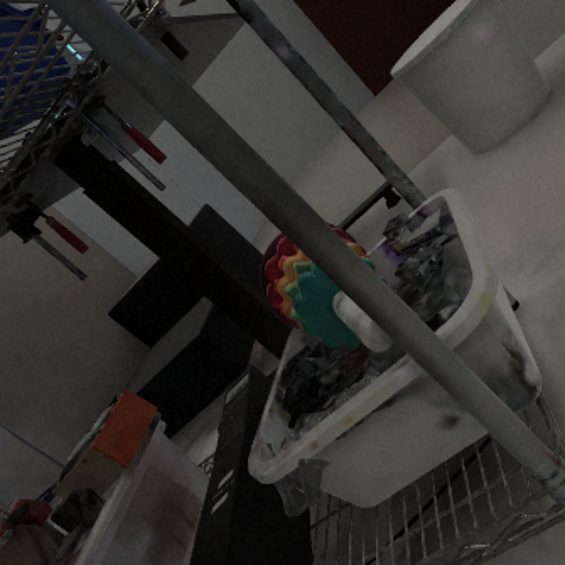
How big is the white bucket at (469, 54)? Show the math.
Physical size ~ 36.8 cm
Edge pixels: (435, 21), (531, 117)
Apparent size = sqrt((531 - 435)**2 + (117 - 21)**2) = 136 px
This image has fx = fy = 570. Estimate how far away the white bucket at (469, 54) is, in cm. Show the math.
Depth = focal length * physical size / apparent size = 570 * 36.8 / 136 = 154.2 cm
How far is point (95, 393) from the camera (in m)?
2.066
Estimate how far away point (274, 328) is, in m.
1.313
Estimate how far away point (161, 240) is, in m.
1.216
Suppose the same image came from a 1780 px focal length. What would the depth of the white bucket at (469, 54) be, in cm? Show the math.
Depth = focal length * physical size / apparent size = 1780 * 36.8 / 136 = 481.6 cm
